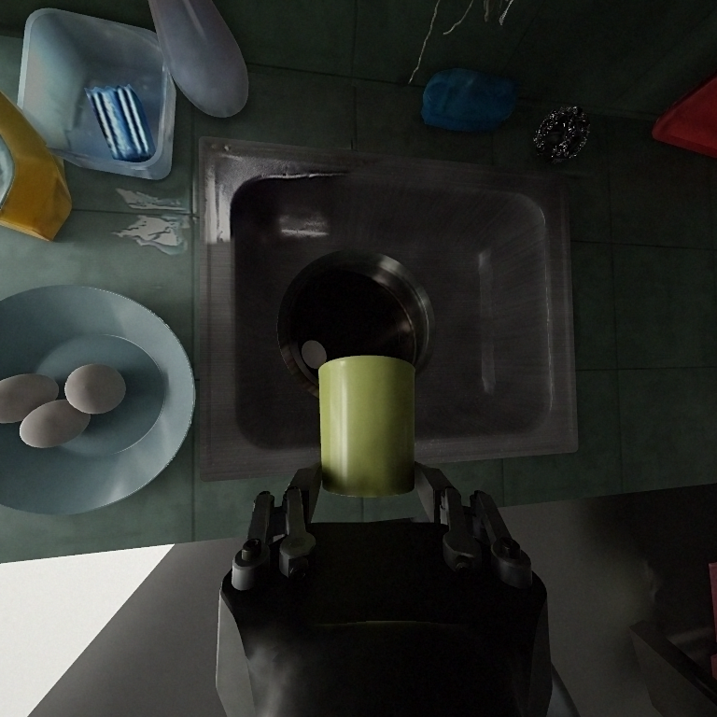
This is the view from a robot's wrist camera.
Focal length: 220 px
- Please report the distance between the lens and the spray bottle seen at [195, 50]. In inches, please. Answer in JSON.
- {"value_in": 8.9}
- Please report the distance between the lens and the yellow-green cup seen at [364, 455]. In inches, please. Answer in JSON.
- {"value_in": 5.4}
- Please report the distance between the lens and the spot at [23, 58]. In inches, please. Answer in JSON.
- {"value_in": 9.0}
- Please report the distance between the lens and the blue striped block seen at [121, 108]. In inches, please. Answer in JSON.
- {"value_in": 10.0}
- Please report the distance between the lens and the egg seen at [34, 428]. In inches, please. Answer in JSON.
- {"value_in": 8.4}
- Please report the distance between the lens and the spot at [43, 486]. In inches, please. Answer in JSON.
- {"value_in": 9.2}
